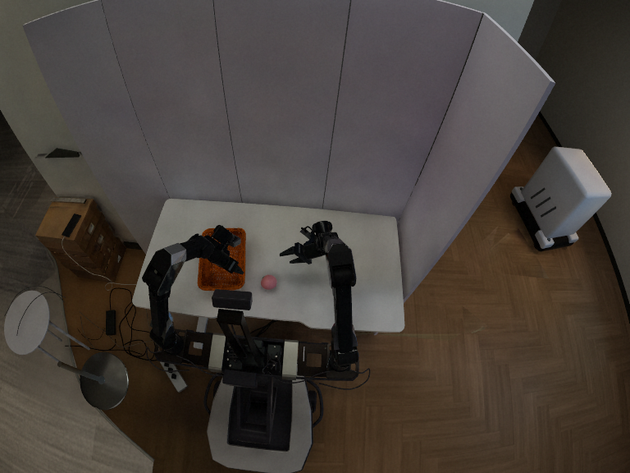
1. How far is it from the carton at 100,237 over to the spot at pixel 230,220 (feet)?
They're about 3.6 feet apart.
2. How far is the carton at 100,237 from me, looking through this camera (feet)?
Roughly 6.2 feet from the viewpoint.
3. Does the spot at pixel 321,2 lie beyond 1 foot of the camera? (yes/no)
yes
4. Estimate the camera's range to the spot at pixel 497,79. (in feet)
About 2.3 feet from the camera.
